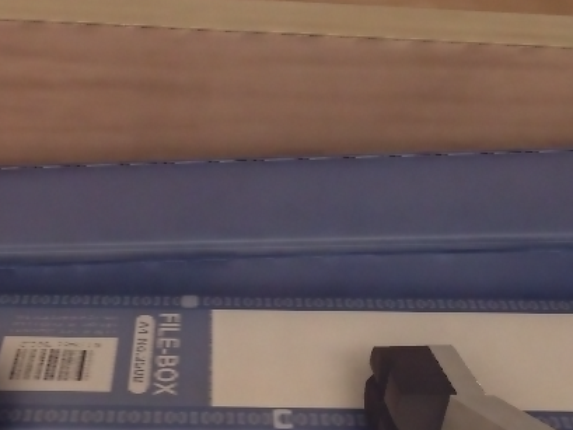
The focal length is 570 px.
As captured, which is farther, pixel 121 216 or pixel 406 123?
pixel 406 123

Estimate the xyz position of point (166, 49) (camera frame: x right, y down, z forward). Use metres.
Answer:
(-0.029, -0.039, 0.140)

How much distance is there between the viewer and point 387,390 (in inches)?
4.11

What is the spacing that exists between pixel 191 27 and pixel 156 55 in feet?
0.035

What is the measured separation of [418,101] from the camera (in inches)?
6.20

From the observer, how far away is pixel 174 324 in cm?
13.0

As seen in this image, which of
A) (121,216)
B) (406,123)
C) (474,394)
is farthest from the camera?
(406,123)

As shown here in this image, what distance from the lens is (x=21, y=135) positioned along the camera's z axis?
15.0 cm

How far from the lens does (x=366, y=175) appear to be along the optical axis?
15.5cm

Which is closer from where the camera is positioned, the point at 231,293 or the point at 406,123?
the point at 231,293

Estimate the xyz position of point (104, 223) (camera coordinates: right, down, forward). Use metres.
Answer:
(-0.044, 0.002, 0.134)

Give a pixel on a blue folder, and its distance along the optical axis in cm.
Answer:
[530, 241], 13.9 cm

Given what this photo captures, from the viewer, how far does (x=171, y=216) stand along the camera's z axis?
13.7 cm

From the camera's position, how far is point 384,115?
0.159m

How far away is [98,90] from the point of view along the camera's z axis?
0.144 metres

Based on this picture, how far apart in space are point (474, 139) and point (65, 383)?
0.123 m

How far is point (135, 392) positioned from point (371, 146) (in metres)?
0.092

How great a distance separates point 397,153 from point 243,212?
1.94 inches
